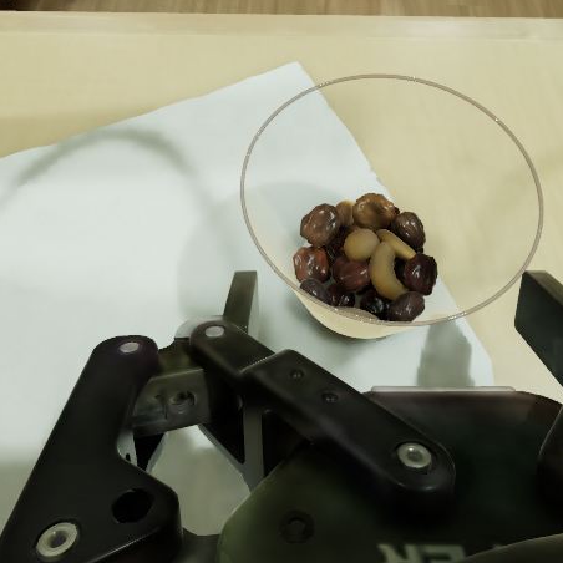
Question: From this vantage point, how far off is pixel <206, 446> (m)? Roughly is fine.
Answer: 0.18 metres.

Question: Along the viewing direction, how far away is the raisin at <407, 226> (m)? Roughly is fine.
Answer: 0.19 metres from the camera.

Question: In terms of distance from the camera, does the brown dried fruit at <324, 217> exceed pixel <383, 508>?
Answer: Yep.

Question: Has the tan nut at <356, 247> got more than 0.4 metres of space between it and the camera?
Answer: Nope.

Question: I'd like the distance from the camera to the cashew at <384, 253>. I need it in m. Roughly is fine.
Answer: The depth is 0.18 metres.

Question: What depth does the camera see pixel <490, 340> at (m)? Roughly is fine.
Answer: Looks like 0.19 metres.

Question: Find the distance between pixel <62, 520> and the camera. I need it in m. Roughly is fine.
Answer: Roughly 0.07 metres.

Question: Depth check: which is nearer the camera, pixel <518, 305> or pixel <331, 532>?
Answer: I'd say pixel <331, 532>.

